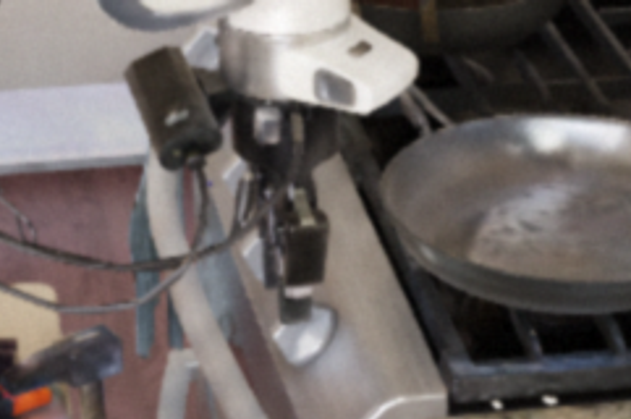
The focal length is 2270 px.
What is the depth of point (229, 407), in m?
1.692
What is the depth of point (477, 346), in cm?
167.2
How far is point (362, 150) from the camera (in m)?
1.837
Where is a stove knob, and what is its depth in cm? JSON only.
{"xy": [305, 336], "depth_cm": 162.5}
